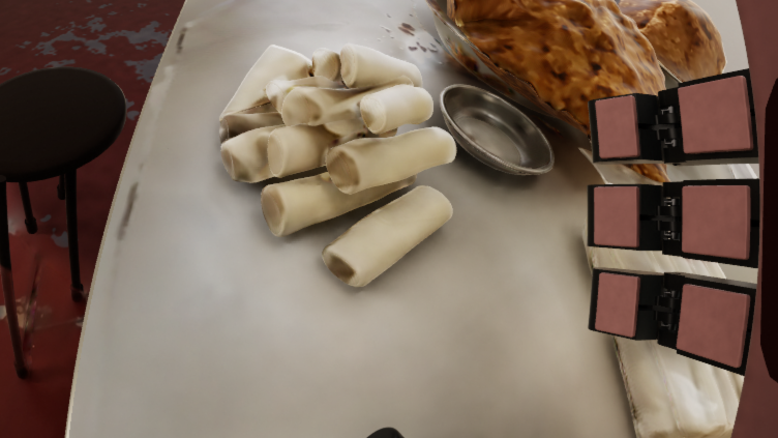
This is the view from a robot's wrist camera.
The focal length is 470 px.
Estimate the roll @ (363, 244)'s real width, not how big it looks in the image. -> 25mm
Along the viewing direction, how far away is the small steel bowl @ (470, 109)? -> 306mm
